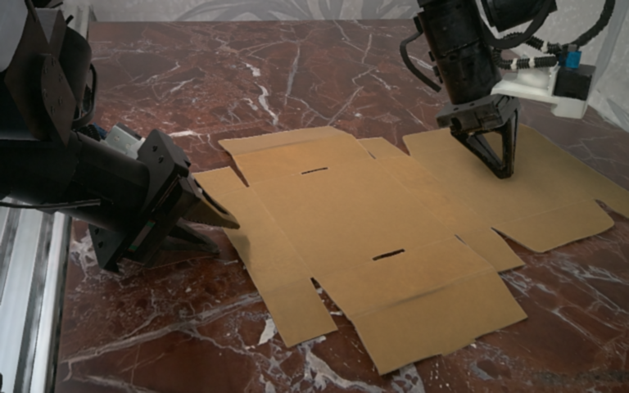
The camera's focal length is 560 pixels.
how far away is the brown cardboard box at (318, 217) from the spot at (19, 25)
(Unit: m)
0.313 metres
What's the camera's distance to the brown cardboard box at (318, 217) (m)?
0.536 metres
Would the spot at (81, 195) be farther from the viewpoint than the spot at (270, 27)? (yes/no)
no
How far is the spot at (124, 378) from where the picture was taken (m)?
0.388 metres
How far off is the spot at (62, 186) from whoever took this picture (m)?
0.373 metres
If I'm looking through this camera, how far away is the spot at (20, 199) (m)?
0.373 metres
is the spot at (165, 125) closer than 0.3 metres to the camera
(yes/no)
no
